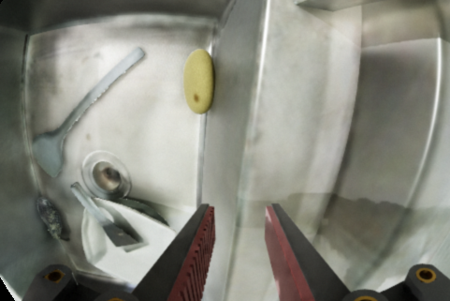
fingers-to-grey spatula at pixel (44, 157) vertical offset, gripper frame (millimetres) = 10 up
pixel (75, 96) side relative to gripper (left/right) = left
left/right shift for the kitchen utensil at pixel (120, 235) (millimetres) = 239 left
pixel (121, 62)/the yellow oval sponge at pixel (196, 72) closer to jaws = yellow oval sponge at pixel (196, 72)
